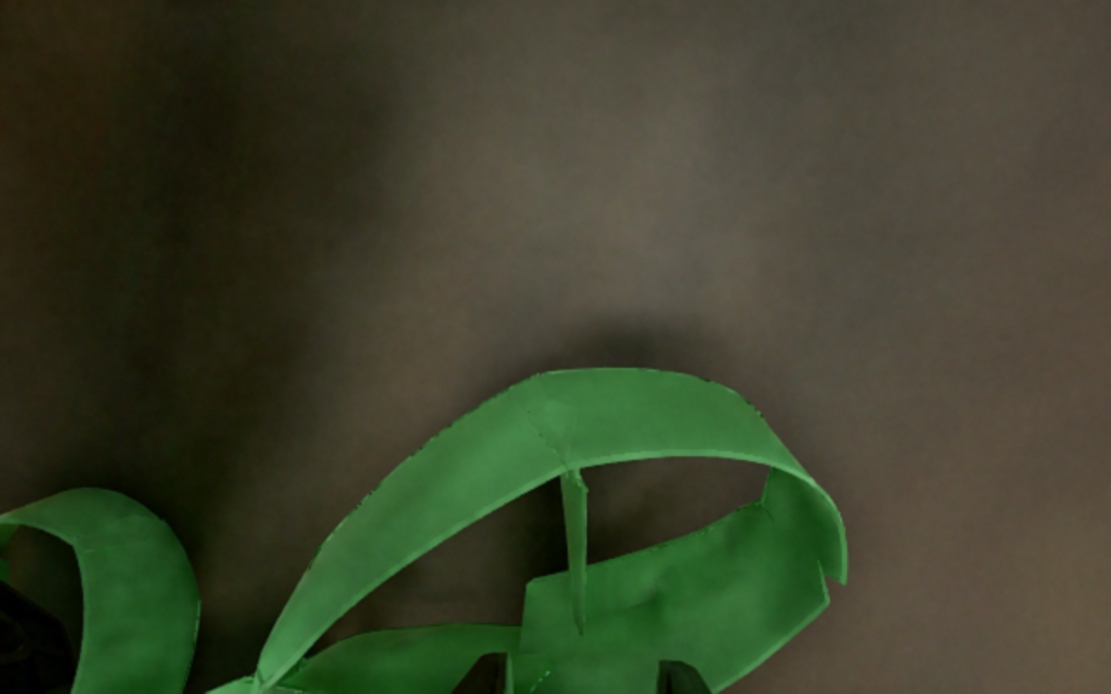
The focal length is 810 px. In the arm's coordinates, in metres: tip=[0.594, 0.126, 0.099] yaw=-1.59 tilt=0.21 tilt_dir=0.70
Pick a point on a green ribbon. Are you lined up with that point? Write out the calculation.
Green ribbon: pixel (728, 611)
Where the gripper would land: (605, 609)
Offset right in the picture ≈ 0.017 m
Offset up in the picture ≈ 0.005 m
Picture right, in the arm's axes = (cos(yaw), sin(yaw)) = (cos(-1.59), sin(-1.59)) = (-0.019, -1.000)
Picture up, in the arm's axes = (-sin(yaw), cos(yaw)) = (1.000, -0.019)
Move = offset right * picture right + offset up * picture up = 0.017 * (-0.019, -1.000) + 0.005 * (1.000, -0.019) = (0.005, -0.017) m
New position = tip + move = (0.594, 0.126) + (0.005, -0.017) = (0.599, 0.109) m
Length of the move = sqrt(0.005^2 + (-0.017)^2) = 0.018 m
Lined up (within 0.02 m)? 0.018 < 0.02, so yes
